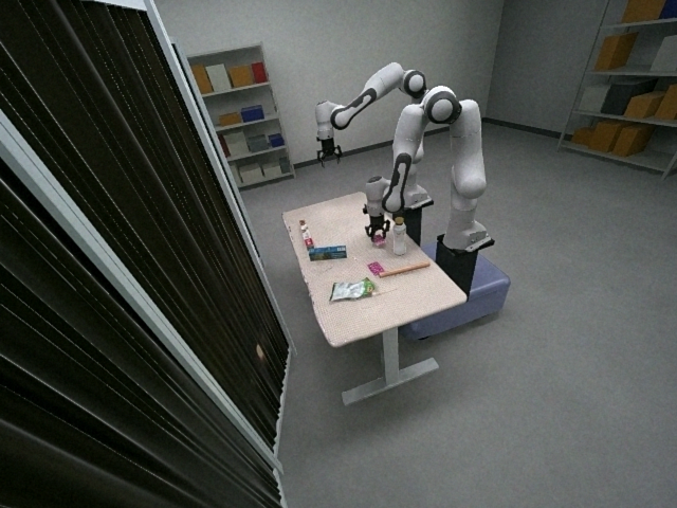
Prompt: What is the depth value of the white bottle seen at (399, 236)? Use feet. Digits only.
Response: 4.2

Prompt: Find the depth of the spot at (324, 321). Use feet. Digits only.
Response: 3.6

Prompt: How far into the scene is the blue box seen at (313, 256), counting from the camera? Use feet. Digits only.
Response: 4.6

